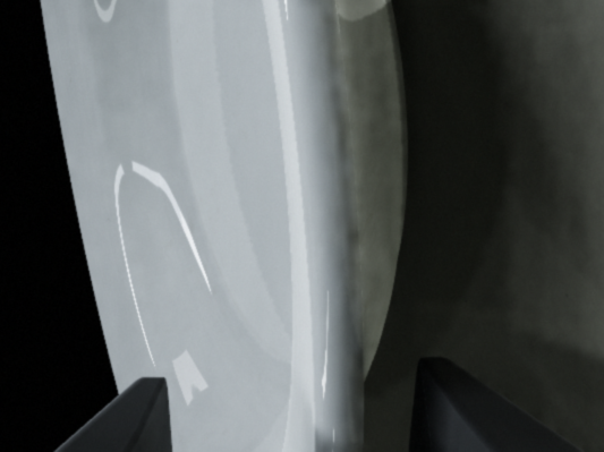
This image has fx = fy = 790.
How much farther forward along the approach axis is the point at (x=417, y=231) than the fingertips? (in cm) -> About 4.3cm
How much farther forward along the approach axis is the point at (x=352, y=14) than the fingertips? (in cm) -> About 2.6cm
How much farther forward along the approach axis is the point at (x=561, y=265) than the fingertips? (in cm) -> About 1.4cm
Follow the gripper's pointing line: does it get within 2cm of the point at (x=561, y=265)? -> No
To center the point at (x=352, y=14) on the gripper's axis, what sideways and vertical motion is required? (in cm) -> Right: 0.7cm, up: 3.7cm
